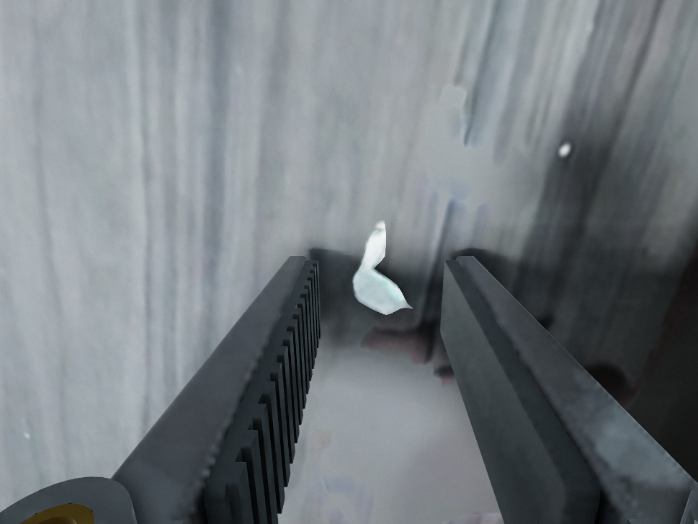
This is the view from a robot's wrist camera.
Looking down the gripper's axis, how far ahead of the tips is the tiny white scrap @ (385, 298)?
0.6 cm
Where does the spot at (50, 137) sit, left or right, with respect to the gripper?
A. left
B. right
A
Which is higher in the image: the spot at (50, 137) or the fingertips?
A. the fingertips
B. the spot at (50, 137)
B
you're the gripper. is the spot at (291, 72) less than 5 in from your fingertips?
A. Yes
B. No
A
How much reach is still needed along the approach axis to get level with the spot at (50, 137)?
1.2 cm
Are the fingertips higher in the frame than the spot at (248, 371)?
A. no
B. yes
B
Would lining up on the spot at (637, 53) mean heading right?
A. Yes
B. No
A
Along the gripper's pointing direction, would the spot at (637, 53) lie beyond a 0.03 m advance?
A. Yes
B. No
B
